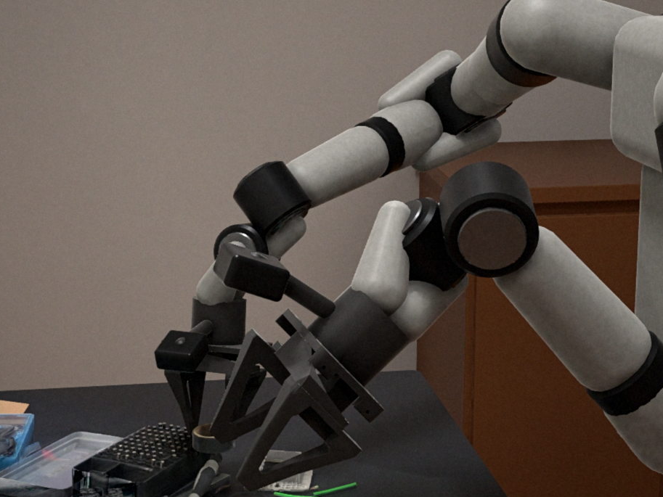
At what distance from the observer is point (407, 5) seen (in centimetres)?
353.7

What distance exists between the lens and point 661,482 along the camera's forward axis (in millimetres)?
3405

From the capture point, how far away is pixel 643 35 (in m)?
1.550

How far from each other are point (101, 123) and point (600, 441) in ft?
3.851

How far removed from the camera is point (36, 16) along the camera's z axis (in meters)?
3.418

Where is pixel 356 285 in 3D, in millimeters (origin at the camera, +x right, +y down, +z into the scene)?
(17, 25, 1175)

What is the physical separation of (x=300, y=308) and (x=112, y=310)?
392 millimetres

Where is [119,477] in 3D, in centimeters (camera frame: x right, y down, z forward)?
(-22.1, 23.8, 180.6)

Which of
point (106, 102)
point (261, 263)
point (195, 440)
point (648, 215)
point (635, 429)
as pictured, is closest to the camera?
point (261, 263)

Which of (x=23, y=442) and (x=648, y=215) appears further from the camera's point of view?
(x=23, y=442)

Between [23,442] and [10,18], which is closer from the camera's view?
[23,442]

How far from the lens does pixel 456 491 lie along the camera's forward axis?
184.8 centimetres

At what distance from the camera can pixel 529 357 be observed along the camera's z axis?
327.7cm

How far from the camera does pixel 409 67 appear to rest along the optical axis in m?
3.569

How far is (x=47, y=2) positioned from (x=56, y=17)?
1.29 inches

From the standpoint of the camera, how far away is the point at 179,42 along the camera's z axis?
11.410 ft

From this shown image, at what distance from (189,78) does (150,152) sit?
16.9cm

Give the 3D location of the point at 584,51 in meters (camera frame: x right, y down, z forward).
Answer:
(0.240, -0.187, 1.642)

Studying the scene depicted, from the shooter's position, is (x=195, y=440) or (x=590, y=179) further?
(x=590, y=179)

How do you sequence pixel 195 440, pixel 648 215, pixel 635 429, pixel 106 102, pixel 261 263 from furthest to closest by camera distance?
pixel 106 102 → pixel 195 440 → pixel 648 215 → pixel 635 429 → pixel 261 263

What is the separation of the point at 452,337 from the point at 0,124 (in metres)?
0.993

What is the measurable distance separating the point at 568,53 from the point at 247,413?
0.671m

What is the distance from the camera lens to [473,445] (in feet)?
10.832
